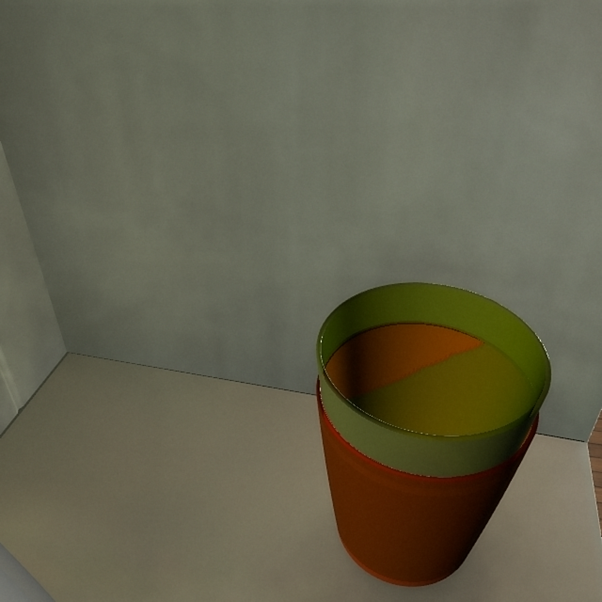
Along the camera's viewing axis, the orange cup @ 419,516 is 8.0in out.
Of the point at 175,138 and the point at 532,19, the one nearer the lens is the point at 532,19.
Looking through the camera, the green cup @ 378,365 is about 10.0in away.
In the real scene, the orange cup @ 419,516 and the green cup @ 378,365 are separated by 2.6in, point to point.
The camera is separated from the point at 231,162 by 10.3in.
